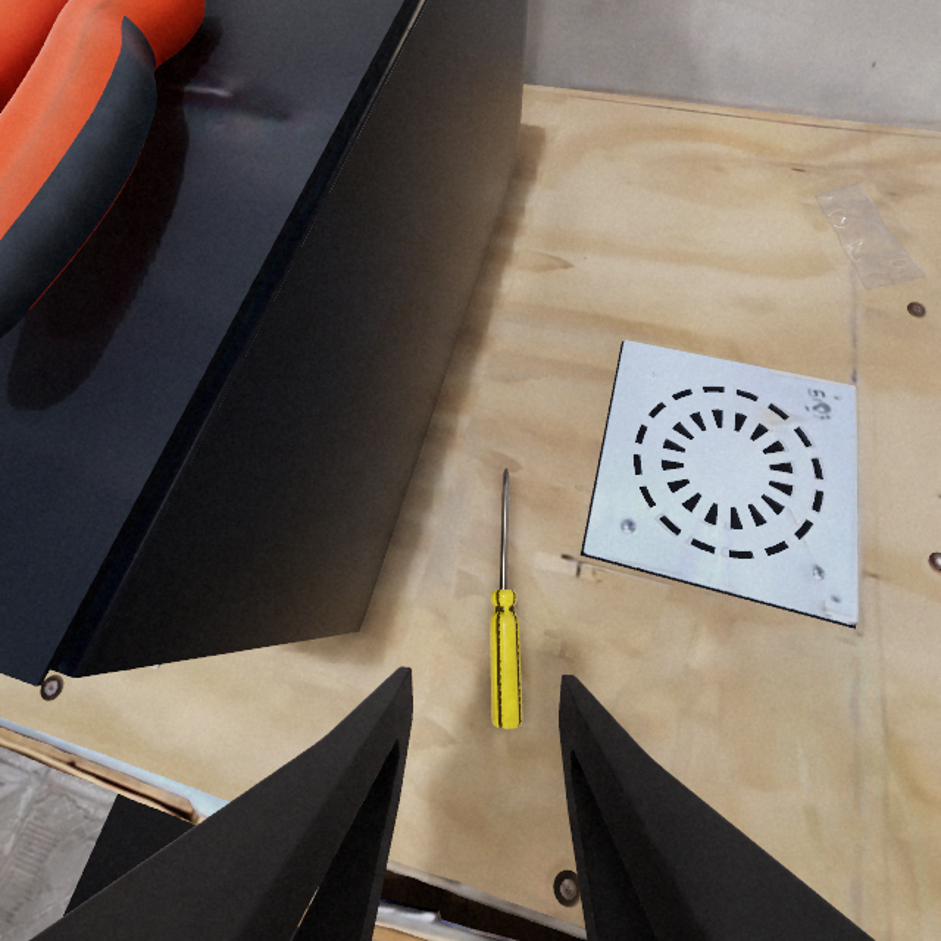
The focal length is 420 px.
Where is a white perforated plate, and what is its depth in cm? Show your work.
Position in the image: (741, 490)
Edge pixels: (600, 456), (857, 507)
Size in pixels = √((857 − 600)² + (507 − 456)²) = 262 px
True size ≈ 15.3 cm
Distance from the camera = focal length × true size / size in pixels = 420 × 15.3 / 262 = 24.5 cm
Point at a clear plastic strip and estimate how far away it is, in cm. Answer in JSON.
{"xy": [859, 224], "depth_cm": 31.3}
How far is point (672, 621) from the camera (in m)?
0.237
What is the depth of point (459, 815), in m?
0.212
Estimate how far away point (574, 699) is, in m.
0.083
